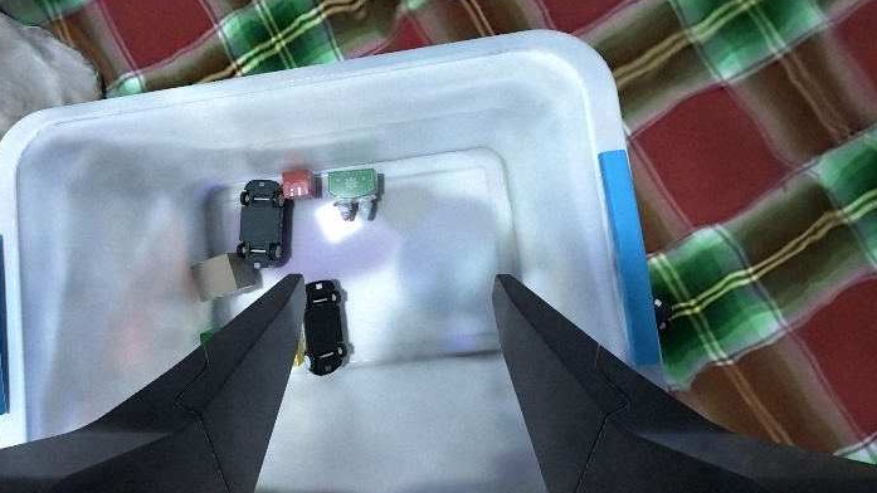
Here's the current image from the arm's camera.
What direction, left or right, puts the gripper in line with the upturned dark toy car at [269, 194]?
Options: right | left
left
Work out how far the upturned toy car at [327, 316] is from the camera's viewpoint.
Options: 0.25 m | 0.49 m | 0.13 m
0.25 m
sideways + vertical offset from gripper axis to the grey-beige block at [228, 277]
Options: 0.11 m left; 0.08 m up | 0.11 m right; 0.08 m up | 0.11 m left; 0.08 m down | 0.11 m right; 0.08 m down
0.11 m left; 0.08 m down
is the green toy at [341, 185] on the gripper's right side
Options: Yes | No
No
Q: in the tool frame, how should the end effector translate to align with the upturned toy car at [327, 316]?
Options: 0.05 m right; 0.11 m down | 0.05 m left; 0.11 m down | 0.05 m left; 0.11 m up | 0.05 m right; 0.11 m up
0.05 m left; 0.11 m down
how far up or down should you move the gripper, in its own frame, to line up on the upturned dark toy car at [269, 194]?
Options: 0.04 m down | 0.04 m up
0.04 m down
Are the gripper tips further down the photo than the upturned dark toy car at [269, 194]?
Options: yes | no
yes
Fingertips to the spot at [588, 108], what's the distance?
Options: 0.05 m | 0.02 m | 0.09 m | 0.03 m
0.09 m
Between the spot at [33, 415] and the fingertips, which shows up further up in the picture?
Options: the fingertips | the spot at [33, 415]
the fingertips
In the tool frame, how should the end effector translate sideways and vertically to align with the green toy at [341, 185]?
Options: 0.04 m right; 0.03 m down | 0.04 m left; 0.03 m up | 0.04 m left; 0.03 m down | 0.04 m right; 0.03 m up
0.04 m left; 0.03 m down
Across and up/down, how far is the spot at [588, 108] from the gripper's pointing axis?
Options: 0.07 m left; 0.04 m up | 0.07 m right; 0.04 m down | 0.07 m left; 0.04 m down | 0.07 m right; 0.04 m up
0.07 m right; 0.04 m up
